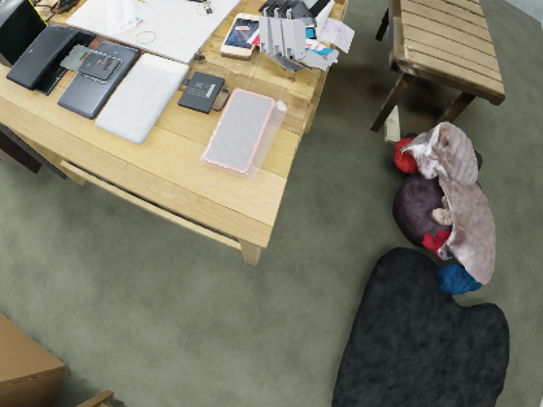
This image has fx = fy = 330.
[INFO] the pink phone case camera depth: 22.5 inches
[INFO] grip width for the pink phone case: 4.1 inches
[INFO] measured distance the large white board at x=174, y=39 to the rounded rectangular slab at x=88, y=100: 8.8 inches
